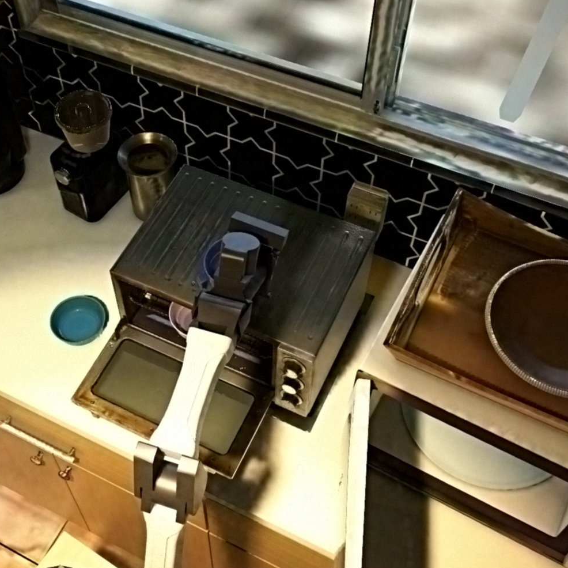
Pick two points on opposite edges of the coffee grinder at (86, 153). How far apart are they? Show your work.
Actual span ≈ 30.3 cm
Endpoints: (79, 90), (95, 222)
Span in the image = √((95 − 79)² + (222 − 90)²) = 133 px
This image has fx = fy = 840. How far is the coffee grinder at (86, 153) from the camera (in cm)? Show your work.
Distance = focal length × actual span / span in the image = 840 × 30.3 / 133 = 191.4 cm
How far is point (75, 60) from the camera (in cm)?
185.2
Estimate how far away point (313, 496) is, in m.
1.559
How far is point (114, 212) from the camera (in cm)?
197.6
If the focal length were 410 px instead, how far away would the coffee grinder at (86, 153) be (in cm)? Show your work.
Distance = focal length × actual span / span in the image = 410 × 30.3 / 133 = 93.4 cm
